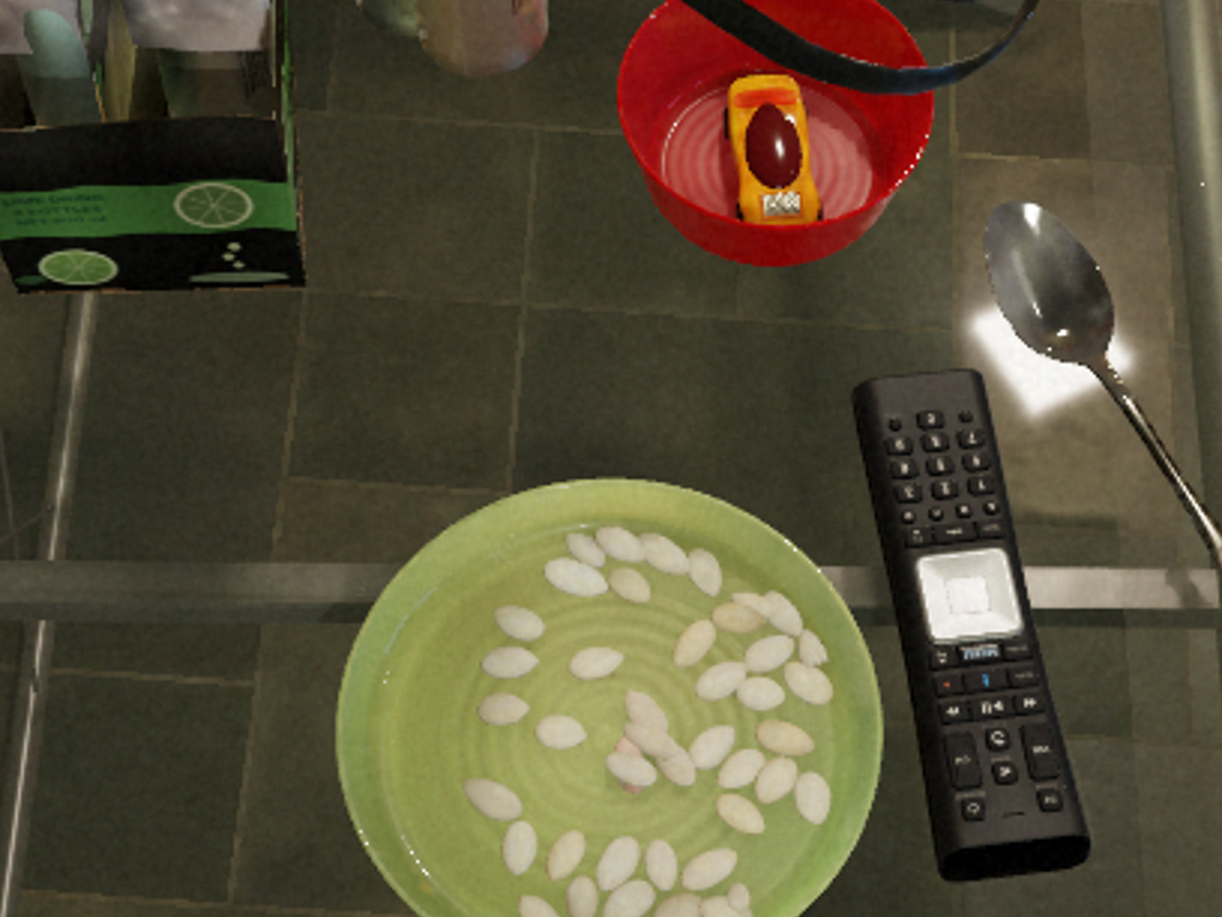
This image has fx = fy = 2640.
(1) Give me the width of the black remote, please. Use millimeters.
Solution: Roughly 47 millimetres
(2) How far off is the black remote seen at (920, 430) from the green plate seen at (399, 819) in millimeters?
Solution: Roughly 232 millimetres
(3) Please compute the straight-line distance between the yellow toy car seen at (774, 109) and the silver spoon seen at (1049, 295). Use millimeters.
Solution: Roughly 128 millimetres
